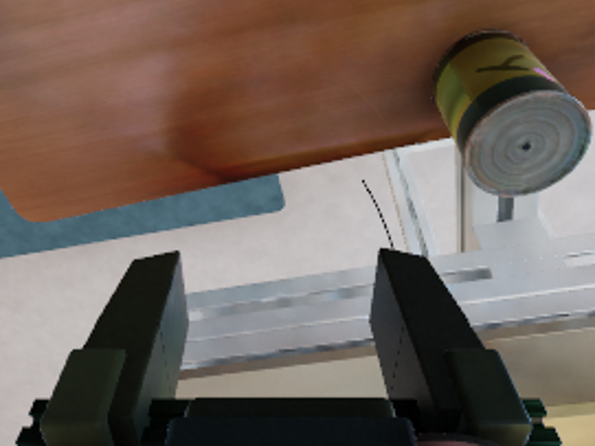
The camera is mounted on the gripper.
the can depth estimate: 7.1 inches
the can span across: 1.6 inches
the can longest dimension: 2.8 inches
